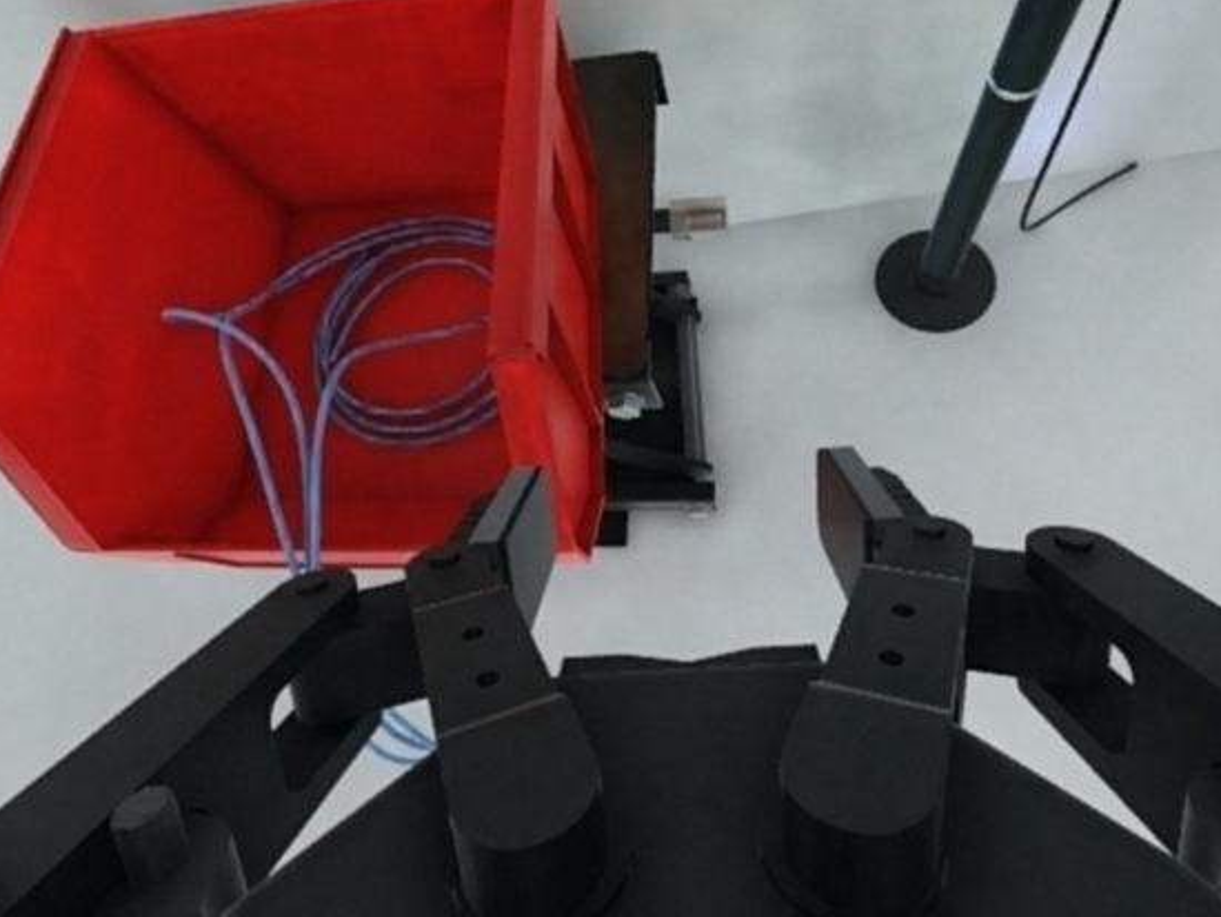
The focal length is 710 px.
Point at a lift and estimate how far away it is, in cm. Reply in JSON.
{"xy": [644, 323], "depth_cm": 36.2}
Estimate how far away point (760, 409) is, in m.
0.659
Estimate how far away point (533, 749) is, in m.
0.061
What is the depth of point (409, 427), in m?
0.357
